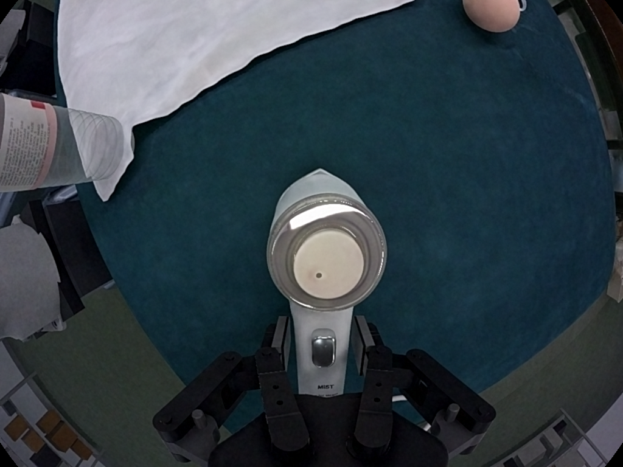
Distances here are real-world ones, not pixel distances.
Calculate the distance from point (x=55, y=116) to point (x=191, y=393). Tell me briefly. 19cm or so.
Who's closer to the camera, point (x=47, y=282) or point (x=191, y=393)? Answer in a sentence. Pretty sure it's point (x=191, y=393).
Which lies at the greater depth: point (x=379, y=6) or point (x=59, y=288)? Answer in a sentence. It's point (x=59, y=288).
I need to know if point (x=162, y=45) is closer than 8cm to the camera. No.
If you stretched a string from point (x=162, y=45) straight to point (x=59, y=288), how long would it be? Tell me briefly. Close to 32cm.
distance camera point (x=55, y=116)
Answer in a sentence. That's 10cm.
